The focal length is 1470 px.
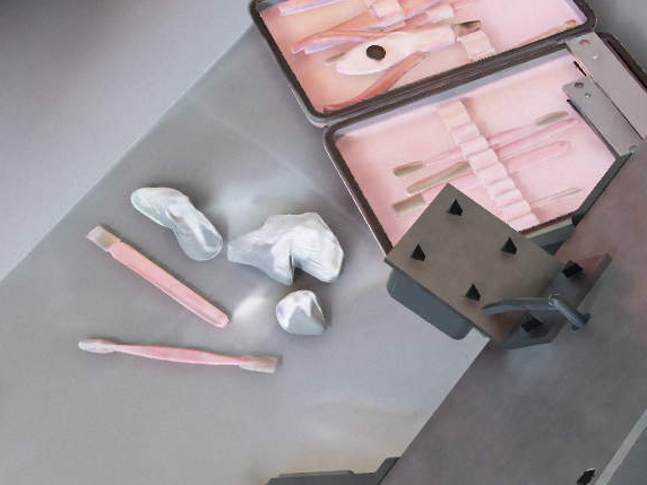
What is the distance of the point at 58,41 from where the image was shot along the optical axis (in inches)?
56.95

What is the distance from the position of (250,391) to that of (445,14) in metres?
0.235

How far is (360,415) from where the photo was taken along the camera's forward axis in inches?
23.31

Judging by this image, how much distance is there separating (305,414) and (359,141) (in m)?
0.150

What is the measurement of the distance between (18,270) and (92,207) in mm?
47

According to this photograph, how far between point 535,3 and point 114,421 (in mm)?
303

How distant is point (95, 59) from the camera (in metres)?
1.424

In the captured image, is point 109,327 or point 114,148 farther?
point 114,148

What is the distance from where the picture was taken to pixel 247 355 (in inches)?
24.29

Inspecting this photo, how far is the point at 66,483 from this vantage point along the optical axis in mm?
585

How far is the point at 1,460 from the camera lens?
0.595 meters

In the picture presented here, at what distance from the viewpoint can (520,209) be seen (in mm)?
644

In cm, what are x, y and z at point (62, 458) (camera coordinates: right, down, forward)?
(-10.6, 8.8, 59.3)

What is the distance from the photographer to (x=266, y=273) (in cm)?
64.4

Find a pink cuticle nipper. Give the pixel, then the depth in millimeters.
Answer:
(406, 44), 716 millimeters

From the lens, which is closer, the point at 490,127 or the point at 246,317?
the point at 246,317

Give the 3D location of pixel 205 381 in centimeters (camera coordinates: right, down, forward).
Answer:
(-4.9, 5.8, 61.0)

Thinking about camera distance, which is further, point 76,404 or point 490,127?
point 490,127
